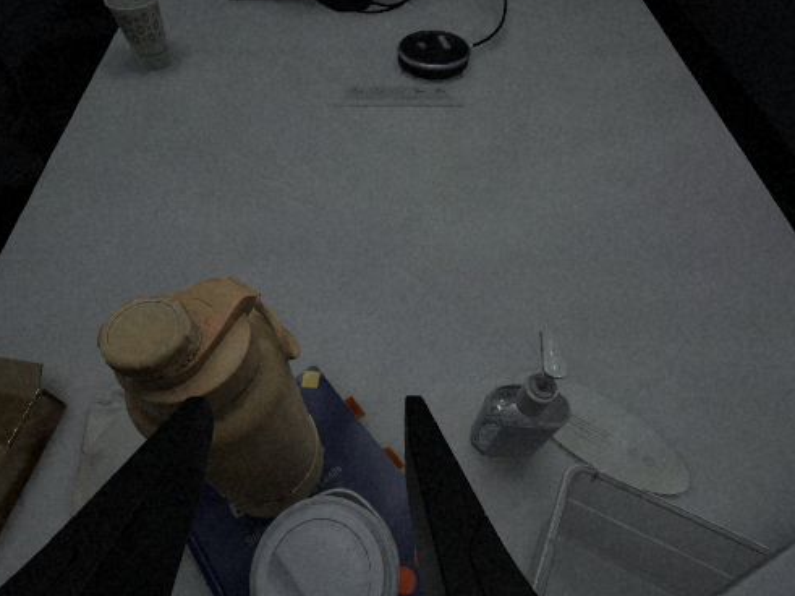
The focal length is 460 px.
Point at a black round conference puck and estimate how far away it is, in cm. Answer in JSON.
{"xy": [429, 47], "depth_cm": 85.7}
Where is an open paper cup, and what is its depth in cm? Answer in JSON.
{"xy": [146, 21], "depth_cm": 79.7}
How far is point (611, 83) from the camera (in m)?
0.861
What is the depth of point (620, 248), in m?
0.637
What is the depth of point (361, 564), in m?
0.269
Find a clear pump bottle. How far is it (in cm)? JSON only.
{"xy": [507, 421], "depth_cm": 39.4}
